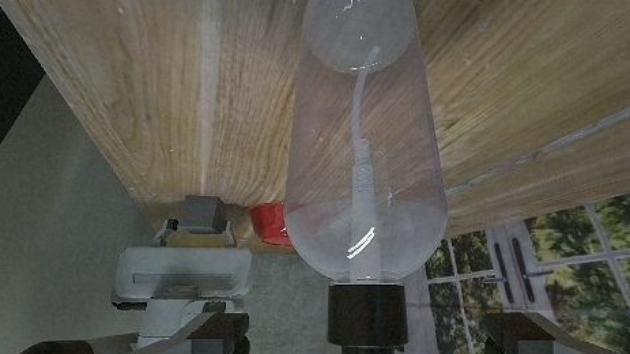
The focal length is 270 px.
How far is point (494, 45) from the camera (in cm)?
18.3
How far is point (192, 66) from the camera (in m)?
0.200
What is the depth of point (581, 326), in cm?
46.0
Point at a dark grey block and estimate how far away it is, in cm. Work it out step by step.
Location: (202, 214)
Opposite edges: (201, 233), (203, 196)
Size in the image = √((203 − 201)² + (233 − 196)²) = 37 px
Real size ≈ 6.5 cm
Distance = focal length × real size ÷ size in the image = 270 × 6.5 ÷ 37 = 47.4 cm
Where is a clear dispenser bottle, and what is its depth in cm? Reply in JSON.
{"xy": [372, 192], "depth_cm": 8.6}
